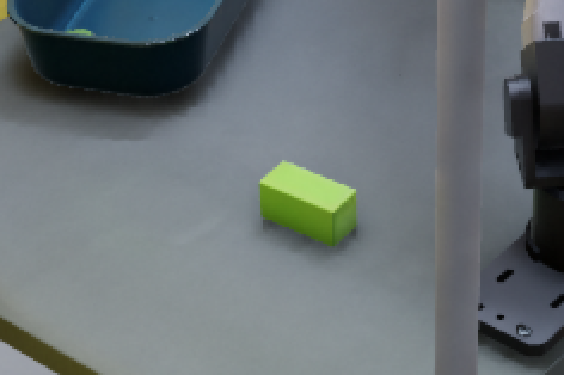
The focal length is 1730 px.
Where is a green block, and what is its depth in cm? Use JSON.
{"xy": [295, 194], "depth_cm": 117.7}
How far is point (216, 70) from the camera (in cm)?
136.7
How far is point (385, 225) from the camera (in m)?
1.19
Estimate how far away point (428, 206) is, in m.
1.21
